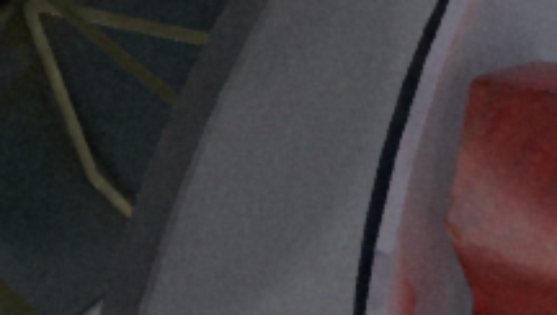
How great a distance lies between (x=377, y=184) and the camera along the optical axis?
0.140 meters

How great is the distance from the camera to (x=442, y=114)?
0.167 m

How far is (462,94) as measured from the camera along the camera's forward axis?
0.171 metres

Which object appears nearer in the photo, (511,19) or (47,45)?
(511,19)

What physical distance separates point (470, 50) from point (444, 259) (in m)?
0.038

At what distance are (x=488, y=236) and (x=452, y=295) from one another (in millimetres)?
28

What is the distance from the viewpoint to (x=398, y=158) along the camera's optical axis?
127 mm

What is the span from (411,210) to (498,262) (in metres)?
0.017

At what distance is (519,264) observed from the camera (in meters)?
0.162

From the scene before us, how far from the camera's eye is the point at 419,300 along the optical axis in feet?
0.574

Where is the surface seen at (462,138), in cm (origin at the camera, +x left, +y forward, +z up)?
(-3.0, 16.4, 0.3)

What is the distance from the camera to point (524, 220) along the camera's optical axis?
6.20 inches

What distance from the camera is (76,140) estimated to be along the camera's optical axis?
1117 mm

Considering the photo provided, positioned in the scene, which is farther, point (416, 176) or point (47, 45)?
point (47, 45)

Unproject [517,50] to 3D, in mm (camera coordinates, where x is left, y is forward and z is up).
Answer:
(-44, 186, 20)
